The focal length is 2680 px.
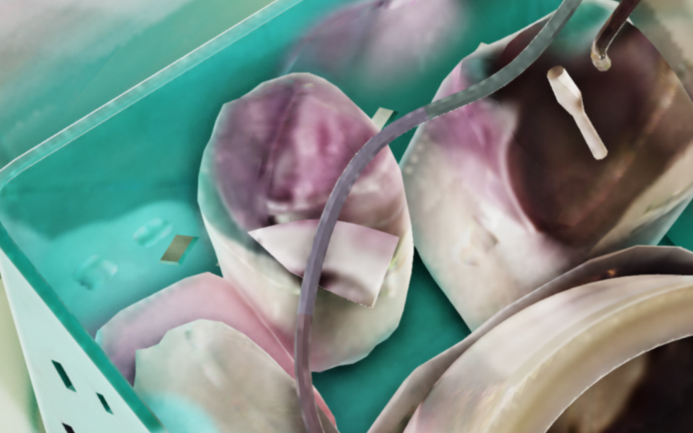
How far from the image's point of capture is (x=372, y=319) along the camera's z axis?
18.78 inches

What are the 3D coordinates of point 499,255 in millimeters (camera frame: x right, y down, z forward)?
(27, 7, 472)

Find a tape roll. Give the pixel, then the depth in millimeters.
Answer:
[543,353], 400 millimeters

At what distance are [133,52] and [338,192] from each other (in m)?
0.06

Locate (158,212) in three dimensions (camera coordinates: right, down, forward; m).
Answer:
(-0.033, -0.001, 0.478)

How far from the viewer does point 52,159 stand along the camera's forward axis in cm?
45.1

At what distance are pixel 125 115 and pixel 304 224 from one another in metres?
0.04

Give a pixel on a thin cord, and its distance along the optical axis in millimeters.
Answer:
(346,179), 440 millimeters

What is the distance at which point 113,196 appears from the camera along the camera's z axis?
1.532ft

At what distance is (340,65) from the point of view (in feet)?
1.59

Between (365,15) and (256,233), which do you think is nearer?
(256,233)

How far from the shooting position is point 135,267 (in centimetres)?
48.3

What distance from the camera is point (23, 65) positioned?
1.489 feet

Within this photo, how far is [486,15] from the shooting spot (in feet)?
1.65

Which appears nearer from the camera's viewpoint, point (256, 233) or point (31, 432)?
point (256, 233)

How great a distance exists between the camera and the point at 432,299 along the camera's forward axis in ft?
1.66

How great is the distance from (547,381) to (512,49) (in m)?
0.08
